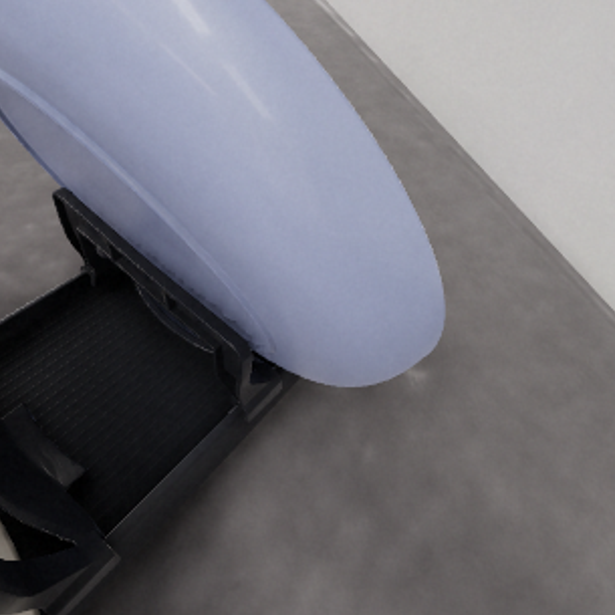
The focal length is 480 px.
If I'm looking through this camera, how far away is the spot at (214, 553)? 193 mm
If I'm looking through this camera, how far away is the blue plate at (87, 27)? 69 mm
If I'm looking through this camera, how far away is the black dish rack at (142, 434)? 201 mm
If I'm looking through this camera, how far away is the spot at (549, 93)? 313 mm
If I'm looking through this camera, how far away is the spot at (601, 422)? 253 mm
